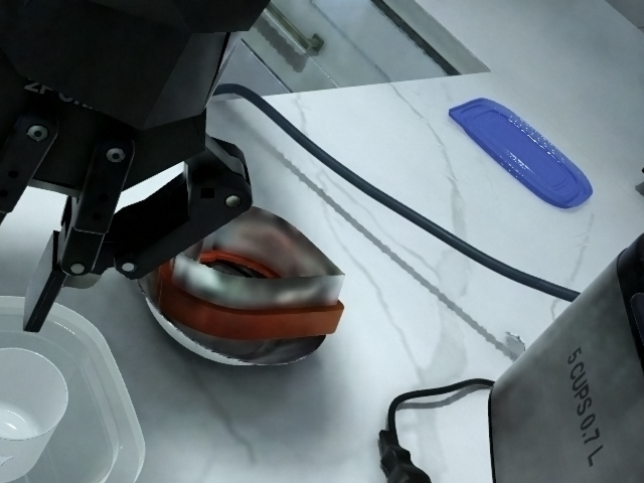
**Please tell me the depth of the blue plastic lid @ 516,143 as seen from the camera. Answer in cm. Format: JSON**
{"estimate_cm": 95.6}

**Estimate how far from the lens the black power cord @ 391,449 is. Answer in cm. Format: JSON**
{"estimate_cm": 52.8}

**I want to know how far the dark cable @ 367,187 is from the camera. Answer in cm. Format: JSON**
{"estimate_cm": 67.5}

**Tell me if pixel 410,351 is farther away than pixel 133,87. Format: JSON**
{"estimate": true}

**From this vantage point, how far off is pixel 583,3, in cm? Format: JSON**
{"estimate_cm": 154.0}

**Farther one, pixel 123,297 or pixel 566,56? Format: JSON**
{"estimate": "pixel 566,56"}

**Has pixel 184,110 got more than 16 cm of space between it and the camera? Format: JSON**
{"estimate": true}

